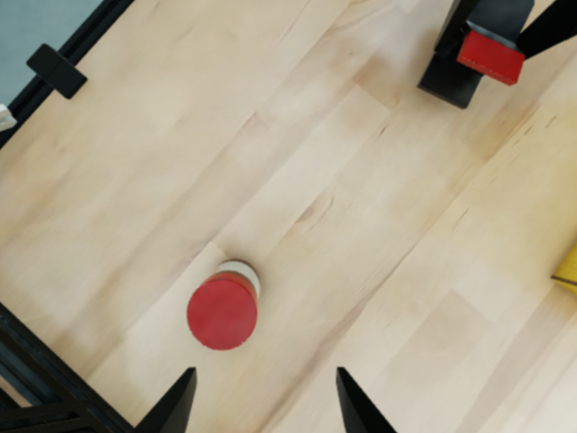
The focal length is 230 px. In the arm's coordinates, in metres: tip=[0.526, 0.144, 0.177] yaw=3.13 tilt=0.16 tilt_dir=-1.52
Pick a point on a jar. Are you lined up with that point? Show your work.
Jar: pixel (236, 293)
Going straight down, the gripper lands at: (269, 298)
Gap right in the image: about -0.021 m
Gap up in the image: about 0.026 m
Image right, in the arm's axes = (cos(yaw), sin(yaw)) = (cos(3.13), sin(3.13)) = (-1.000, 0.012)
Image up, in the arm's axes = (-sin(yaw), cos(yaw)) = (-0.012, -1.000)
Move = gap right * image right + gap up * image up = -0.021 * (-1.000, 0.012) + 0.026 * (-0.012, -1.000) = (0.021, -0.026) m
Target = tip + move = (0.526, 0.144) + (0.021, -0.026) = (0.547, 0.118) m
Distance to move = sqrt(0.021^2 + (-0.026)^2) = 0.033 m
Lined up (within 0.02 m)? 0.033 >= 0.02, so no
